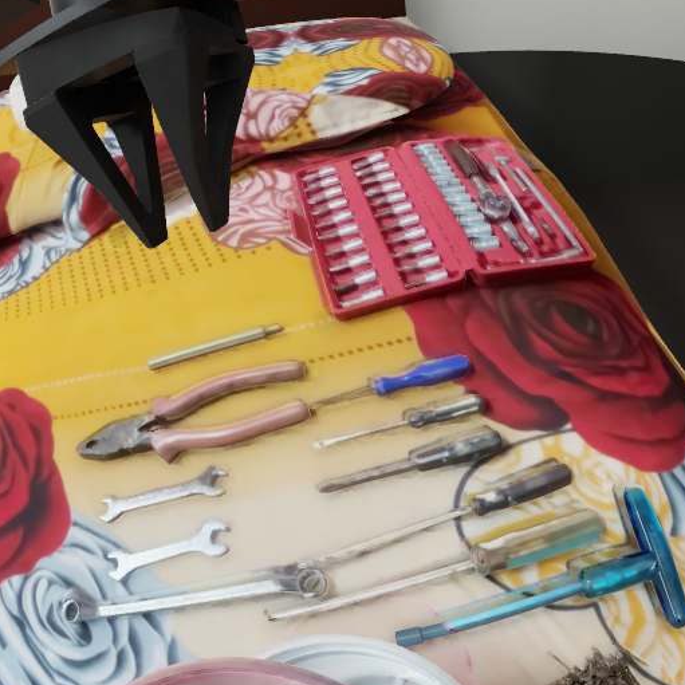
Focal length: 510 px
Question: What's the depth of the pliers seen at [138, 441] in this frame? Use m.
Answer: 0.398 m.

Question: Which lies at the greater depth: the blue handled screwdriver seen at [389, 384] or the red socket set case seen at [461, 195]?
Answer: The red socket set case.

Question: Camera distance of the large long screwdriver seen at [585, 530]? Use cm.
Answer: 29.0 cm.

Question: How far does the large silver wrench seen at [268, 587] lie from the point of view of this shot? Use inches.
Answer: 12.1 in.

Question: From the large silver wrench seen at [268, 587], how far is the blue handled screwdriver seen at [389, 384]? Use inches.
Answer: 6.9 in.

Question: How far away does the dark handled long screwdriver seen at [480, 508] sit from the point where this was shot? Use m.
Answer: 0.319 m.

